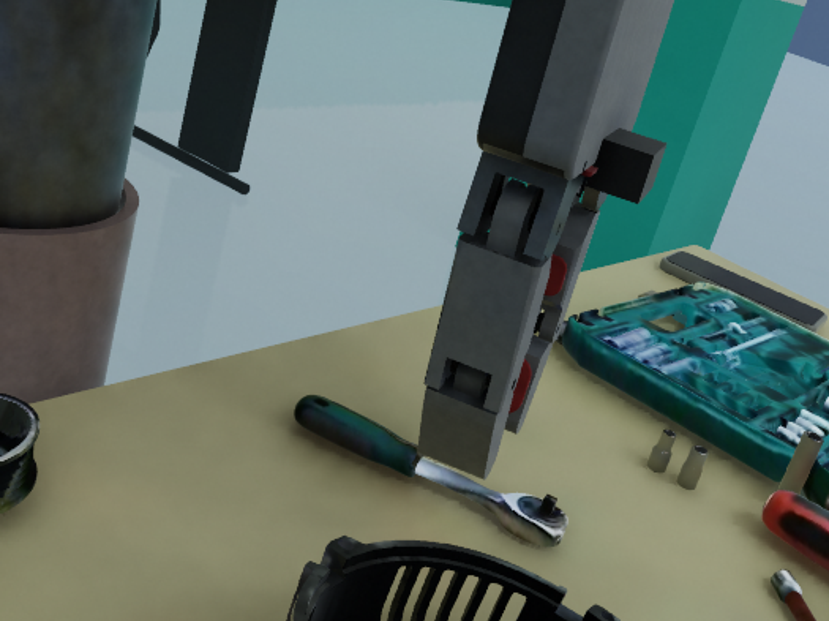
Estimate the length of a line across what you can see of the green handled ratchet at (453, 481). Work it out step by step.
Actual size: about 15.2 cm
Edges: (293, 412), (565, 530)
Apparent size = sqrt((565 - 293)^2 + (530 - 412)^2) = 296 px
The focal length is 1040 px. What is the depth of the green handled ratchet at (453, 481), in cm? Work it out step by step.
Distance from the camera = focal length * actual size / apparent size = 1040 * 15.2 / 296 = 53.4 cm
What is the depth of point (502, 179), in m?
0.424
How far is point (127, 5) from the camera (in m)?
0.511
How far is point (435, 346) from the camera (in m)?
0.451
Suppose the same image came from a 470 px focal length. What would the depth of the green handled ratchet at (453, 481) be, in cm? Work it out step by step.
Distance from the camera = focal length * actual size / apparent size = 470 * 15.2 / 296 = 24.1 cm
